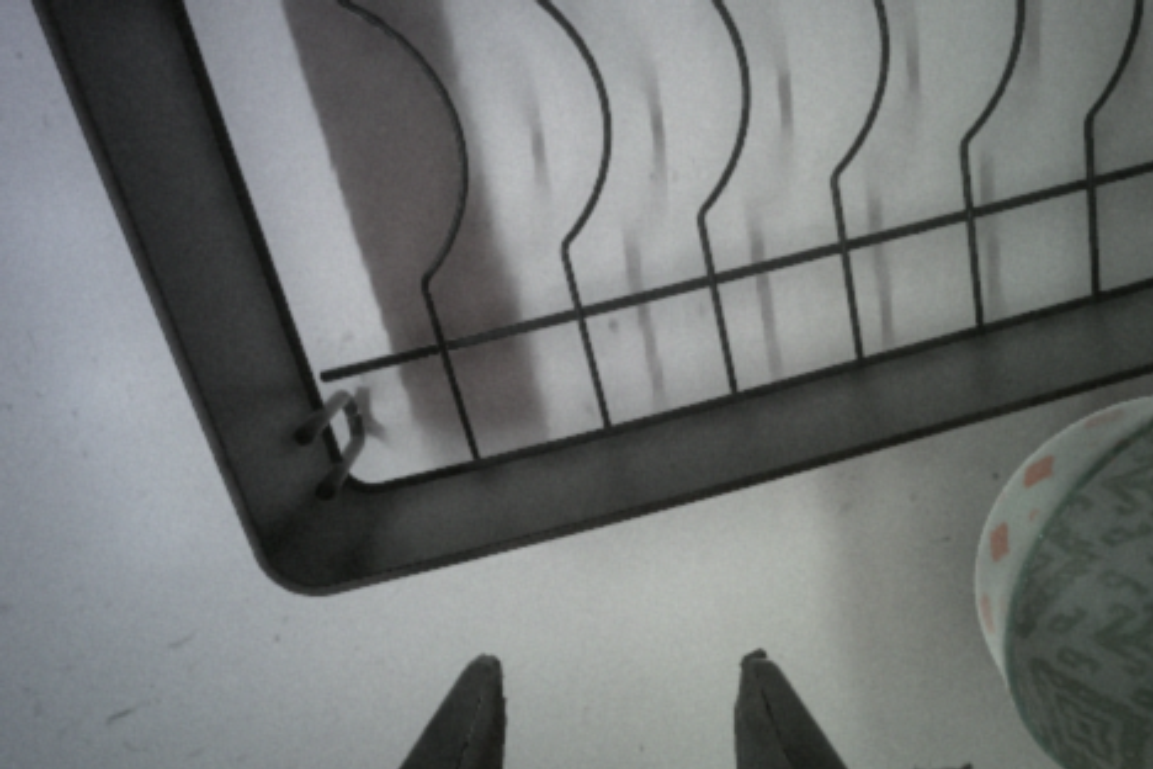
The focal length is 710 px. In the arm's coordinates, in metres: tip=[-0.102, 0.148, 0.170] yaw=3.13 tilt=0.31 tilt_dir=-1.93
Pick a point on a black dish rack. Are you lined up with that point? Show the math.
Black dish rack: at (156, 109)
Spot straight below the gripper: (571, 437)
Gap right in the picture ≈ -0.080 m
Gap up in the picture ≈ 0.083 m
Picture right, in the arm's axes = (cos(yaw), sin(yaw)) = (cos(3.13), sin(3.13)) = (-1.000, 0.012)
Picture up, in the arm's axes = (-sin(yaw), cos(yaw)) = (-0.012, -1.000)
Move = gap right × picture right + gap up × picture up = -0.080 × (-1.000, 0.012) + 0.083 × (-0.012, -1.000) = (0.079, -0.084) m
New position = tip + move = (-0.102, 0.148) + (0.079, -0.084) = (-0.023, 0.064) m
Length of the move = √(0.079² + (-0.084)²) = 0.115 m
Lined up (within 0.02 m)? 0.115 ≥ 0.02, so no
